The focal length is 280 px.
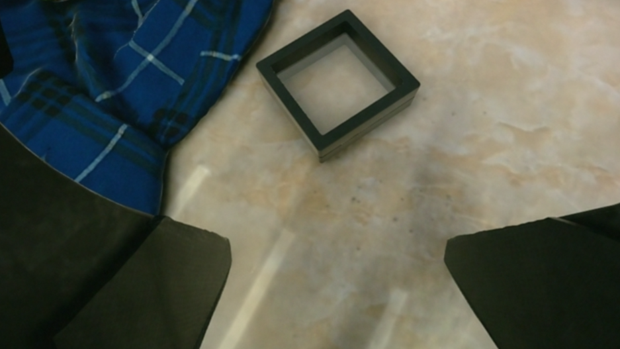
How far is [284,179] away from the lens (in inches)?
6.64

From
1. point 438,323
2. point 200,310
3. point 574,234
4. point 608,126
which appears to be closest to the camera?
point 574,234

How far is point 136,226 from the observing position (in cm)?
6.1

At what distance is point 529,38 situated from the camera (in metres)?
0.182

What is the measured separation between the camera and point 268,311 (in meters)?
0.149

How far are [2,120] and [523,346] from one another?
9.83 inches

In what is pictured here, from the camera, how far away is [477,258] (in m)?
0.092

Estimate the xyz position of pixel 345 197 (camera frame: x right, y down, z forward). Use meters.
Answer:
(0.021, 0.013, 0.163)

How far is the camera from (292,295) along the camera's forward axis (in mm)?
150

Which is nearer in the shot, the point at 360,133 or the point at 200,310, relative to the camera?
the point at 200,310

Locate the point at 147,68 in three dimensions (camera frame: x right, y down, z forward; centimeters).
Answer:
(-9.9, -6.5, 17.2)

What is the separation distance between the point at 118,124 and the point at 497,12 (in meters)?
0.252

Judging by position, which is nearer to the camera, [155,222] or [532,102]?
[155,222]

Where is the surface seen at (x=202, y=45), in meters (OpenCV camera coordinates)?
(-0.067, -0.081, 0.176)

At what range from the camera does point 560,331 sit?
6.3cm

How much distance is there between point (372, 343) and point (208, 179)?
127 millimetres

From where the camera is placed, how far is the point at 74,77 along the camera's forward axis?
0.567ft

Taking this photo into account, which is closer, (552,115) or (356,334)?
(356,334)

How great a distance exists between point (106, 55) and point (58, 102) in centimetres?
4.1

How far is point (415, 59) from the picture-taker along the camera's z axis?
7.27 inches

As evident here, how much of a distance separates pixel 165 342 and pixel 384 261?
11.1cm

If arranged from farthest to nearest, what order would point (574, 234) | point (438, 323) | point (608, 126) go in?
point (608, 126)
point (438, 323)
point (574, 234)
